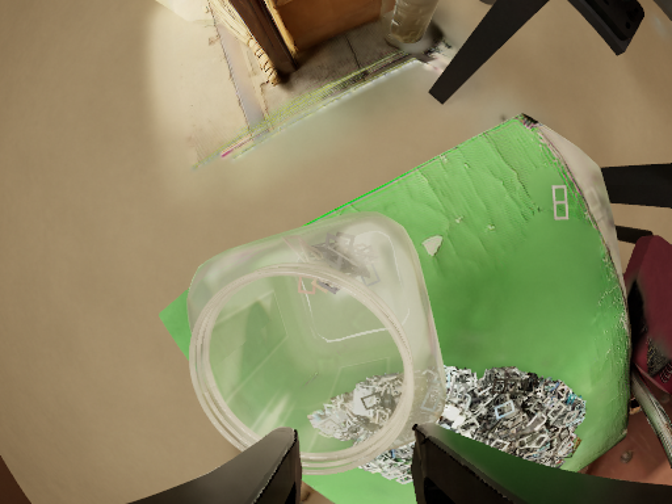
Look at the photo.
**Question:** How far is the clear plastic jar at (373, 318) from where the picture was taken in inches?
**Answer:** 11.1 in

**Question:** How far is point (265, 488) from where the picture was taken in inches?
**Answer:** 1.3 in

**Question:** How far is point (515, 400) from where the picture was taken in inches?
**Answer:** 10.4 in

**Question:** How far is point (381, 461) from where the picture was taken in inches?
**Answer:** 12.1 in

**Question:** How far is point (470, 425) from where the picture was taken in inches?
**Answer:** 10.7 in

